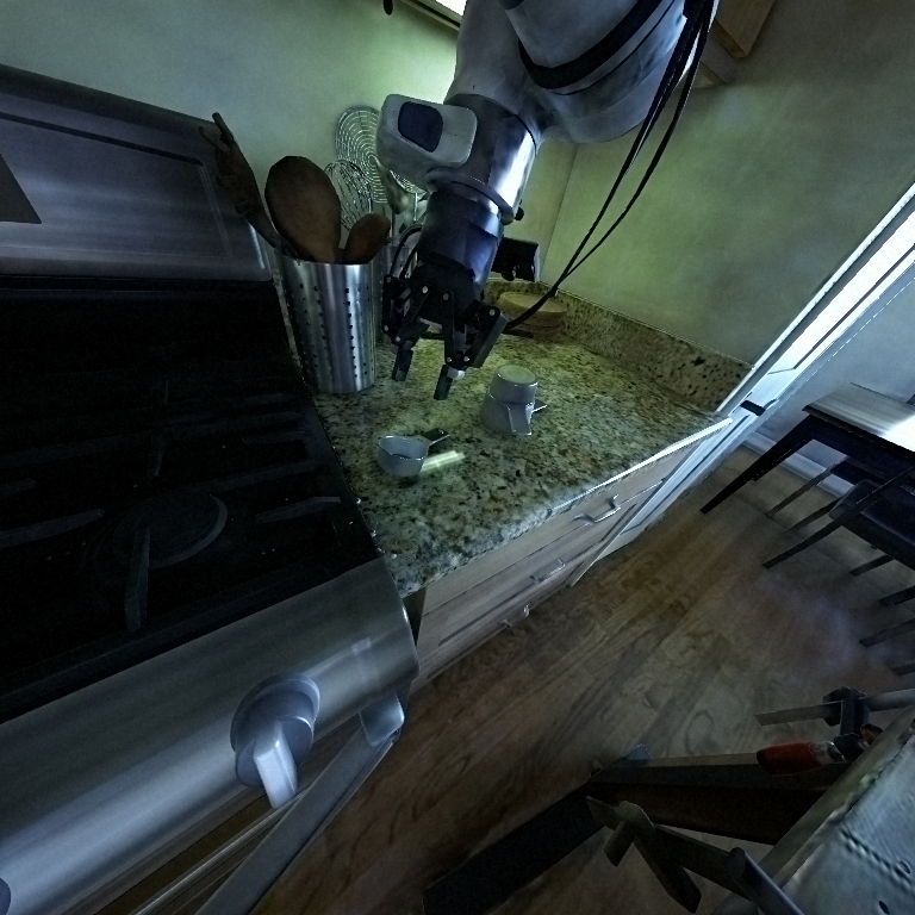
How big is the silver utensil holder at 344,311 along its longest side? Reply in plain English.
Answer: A ruler laid along the silver utensil holder at 344,311 would read about 17.3 cm.
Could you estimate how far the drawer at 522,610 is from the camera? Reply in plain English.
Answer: From where the picture was taken, the drawer at 522,610 is about 97.3 cm away.
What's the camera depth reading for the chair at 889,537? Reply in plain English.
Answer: The distance between the lens and the chair at 889,537 is 115.5 cm.
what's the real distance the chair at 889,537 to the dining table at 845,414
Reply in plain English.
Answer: From the chair at 889,537 to the dining table at 845,414 it is 52.0 cm.
